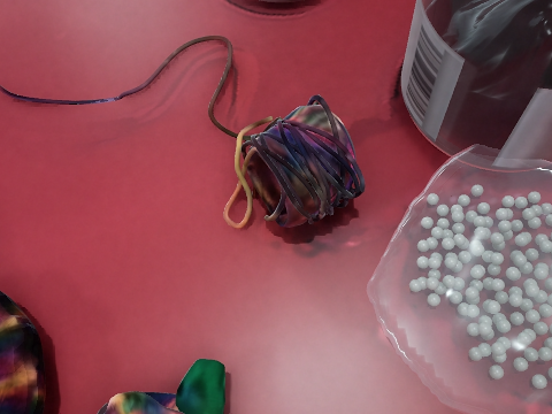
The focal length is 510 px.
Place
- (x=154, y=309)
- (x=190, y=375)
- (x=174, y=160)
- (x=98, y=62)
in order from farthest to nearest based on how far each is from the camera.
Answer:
(x=98, y=62), (x=174, y=160), (x=154, y=309), (x=190, y=375)

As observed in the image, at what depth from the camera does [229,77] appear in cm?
24.4

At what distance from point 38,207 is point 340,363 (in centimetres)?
14.4

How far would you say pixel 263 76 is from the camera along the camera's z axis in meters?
0.242

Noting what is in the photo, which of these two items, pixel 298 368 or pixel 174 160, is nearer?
pixel 298 368

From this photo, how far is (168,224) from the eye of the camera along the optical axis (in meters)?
0.213

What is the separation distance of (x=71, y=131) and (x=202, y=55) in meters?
0.072

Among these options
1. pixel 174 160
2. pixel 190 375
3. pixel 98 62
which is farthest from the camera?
pixel 98 62

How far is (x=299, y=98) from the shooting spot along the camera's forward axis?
0.235 metres

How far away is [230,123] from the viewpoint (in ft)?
0.762

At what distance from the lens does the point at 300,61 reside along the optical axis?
0.802 ft

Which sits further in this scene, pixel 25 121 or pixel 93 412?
pixel 25 121

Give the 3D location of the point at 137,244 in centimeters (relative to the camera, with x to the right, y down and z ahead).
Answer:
(-5.7, 1.5, 21.0)

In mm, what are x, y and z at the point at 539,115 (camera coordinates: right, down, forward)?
(89, -31, 168)

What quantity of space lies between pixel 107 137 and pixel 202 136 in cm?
4.5

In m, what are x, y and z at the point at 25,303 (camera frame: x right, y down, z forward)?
(-0.100, 0.038, 0.204)

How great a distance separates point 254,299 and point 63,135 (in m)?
0.121

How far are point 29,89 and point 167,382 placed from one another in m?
0.161

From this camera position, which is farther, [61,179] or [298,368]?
[61,179]

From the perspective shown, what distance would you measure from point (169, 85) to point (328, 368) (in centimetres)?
15.0

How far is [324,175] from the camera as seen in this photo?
0.177 meters

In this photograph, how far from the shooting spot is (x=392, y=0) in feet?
0.840

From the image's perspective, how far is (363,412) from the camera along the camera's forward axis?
17.5 centimetres
